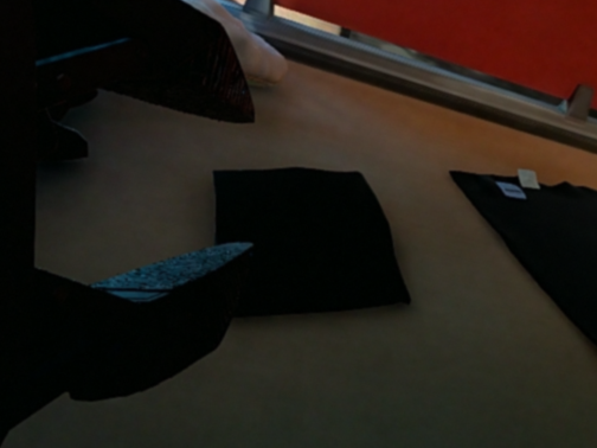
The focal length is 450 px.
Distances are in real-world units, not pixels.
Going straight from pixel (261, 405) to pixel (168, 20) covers 0.19 meters.
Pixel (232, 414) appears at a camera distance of 0.24 meters.
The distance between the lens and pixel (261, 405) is 0.25 meters.
